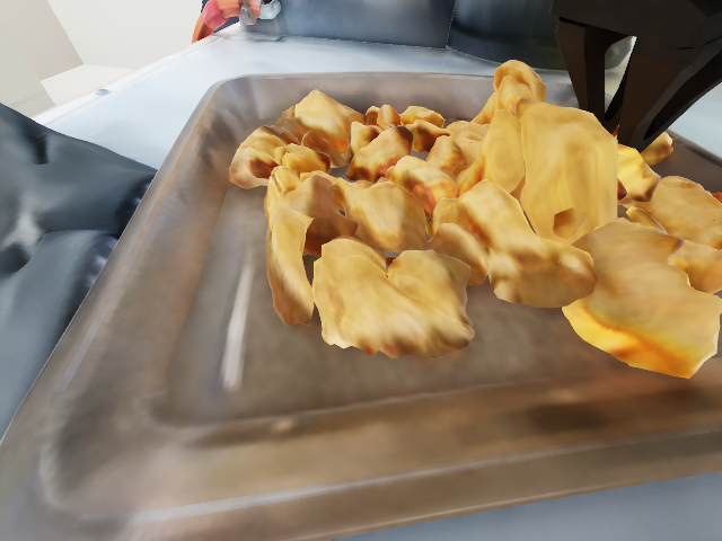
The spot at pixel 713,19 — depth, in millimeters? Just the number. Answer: 96
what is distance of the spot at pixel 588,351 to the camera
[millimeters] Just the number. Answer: 100
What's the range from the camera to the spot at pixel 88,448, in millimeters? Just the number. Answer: 66
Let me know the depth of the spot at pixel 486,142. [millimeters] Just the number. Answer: 114
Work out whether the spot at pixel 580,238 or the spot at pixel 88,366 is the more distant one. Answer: spot at pixel 580,238
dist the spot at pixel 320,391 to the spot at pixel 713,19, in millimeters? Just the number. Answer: 177
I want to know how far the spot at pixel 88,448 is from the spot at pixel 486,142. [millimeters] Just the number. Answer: 152
